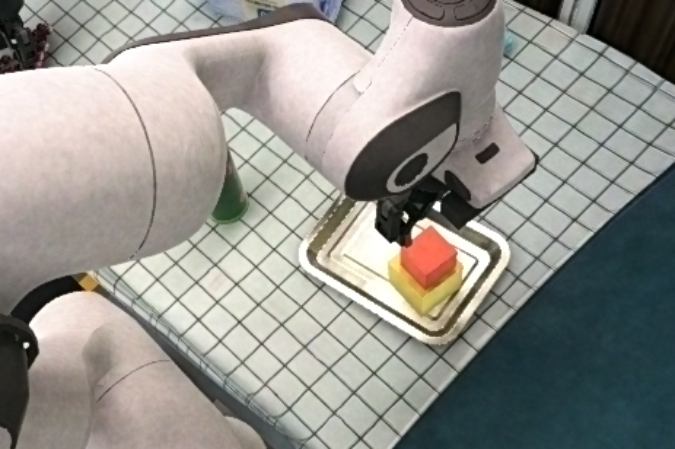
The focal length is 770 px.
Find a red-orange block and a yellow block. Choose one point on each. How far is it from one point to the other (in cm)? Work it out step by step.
Red-orange block: pixel (420, 258), depth ≈ 94.6 cm
Yellow block: pixel (417, 293), depth ≈ 98.1 cm
Offset across the image ≈ 4.1 cm
Depth offset = 98.1 - 94.6 = 3.5 cm
Distance = √(offset across the image² + depth offset²) = √(4.1² + 3.5²) = 5.4 cm
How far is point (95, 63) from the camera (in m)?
1.306
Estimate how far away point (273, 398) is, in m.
1.042
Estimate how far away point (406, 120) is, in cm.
56.0
